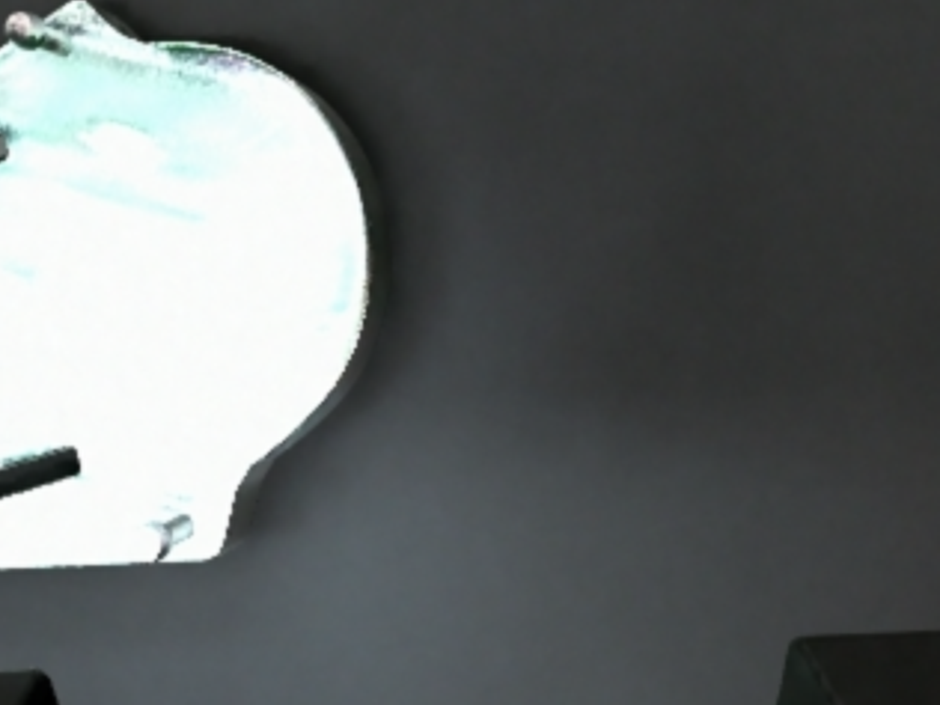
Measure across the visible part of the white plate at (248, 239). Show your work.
Real size ≈ 17.7 cm
Edge pixels: (14, 15), (37, 567)
Size in the image = √((37 - 14)² + (567 - 15)²) = 552 px
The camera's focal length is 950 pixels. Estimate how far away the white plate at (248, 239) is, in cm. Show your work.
Depth = focal length · real size / size in the image = 950 · 17.7 / 552 = 30.5 cm
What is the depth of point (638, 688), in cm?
28.0
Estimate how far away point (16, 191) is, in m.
0.32
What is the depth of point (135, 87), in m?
0.31
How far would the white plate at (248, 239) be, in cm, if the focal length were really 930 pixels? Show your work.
Depth = focal length · real size / size in the image = 930 · 17.7 / 552 = 29.8 cm
